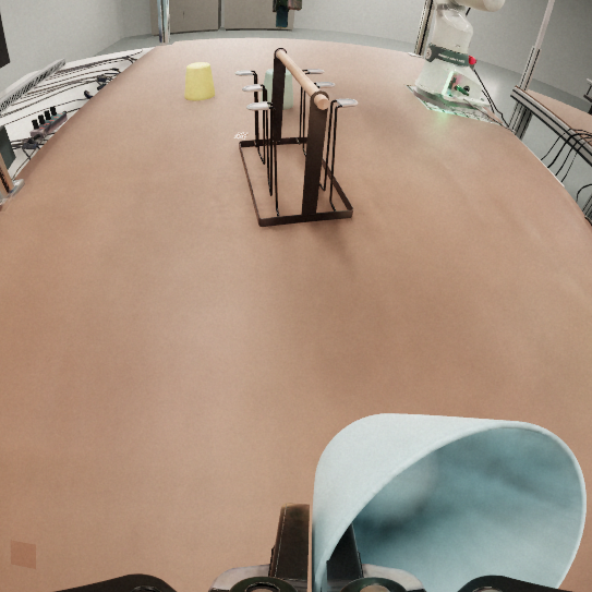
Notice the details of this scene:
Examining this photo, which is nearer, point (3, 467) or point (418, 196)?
point (3, 467)

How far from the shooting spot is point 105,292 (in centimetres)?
37.4

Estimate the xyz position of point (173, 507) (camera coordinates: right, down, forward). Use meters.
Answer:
(-0.100, 0.171, 0.243)

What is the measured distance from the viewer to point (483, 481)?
10.7 cm

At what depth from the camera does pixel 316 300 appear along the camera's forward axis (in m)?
0.387

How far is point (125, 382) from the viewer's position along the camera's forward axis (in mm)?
309

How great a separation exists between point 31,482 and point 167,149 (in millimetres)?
556

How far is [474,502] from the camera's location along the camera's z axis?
0.109m

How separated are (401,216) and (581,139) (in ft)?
4.147

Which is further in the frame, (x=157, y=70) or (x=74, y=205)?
(x=157, y=70)

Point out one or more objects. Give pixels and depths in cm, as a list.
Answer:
- black cup holder (307, 208): 45.1 cm
- yellow cup (197, 83): 71.1 cm

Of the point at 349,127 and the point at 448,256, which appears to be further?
the point at 349,127

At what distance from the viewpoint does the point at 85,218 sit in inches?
17.88

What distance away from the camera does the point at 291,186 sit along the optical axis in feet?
1.706

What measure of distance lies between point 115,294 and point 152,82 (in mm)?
809

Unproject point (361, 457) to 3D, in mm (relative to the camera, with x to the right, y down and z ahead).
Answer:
(16, 41, 83)

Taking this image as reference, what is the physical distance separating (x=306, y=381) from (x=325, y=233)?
0.208 metres

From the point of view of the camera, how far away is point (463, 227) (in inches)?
19.48
